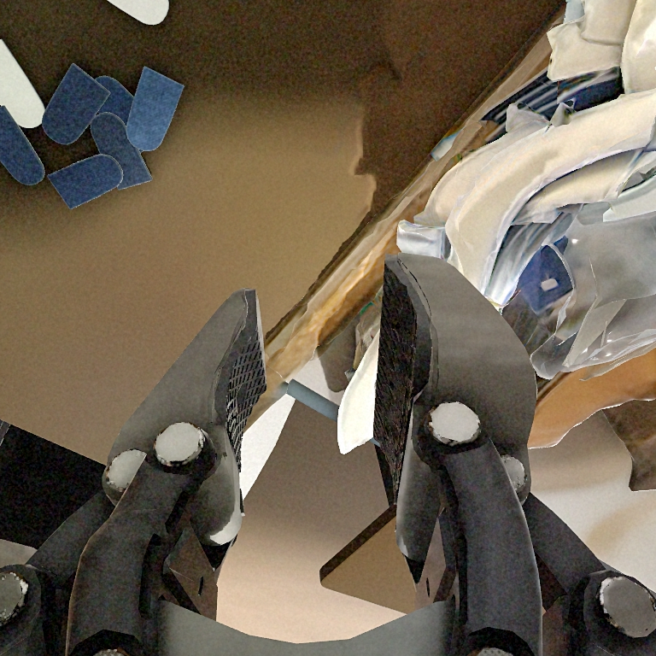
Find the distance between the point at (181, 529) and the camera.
Its depth is about 8.0 centimetres.
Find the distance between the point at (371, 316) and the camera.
Its depth is about 32.2 centimetres.
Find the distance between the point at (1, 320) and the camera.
Its depth is about 31.7 centimetres.
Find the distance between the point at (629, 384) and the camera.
Its depth is about 32.1 centimetres.
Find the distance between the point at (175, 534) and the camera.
Its depth is about 7.8 centimetres.
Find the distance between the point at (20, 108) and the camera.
Its depth is about 25.9 centimetres.
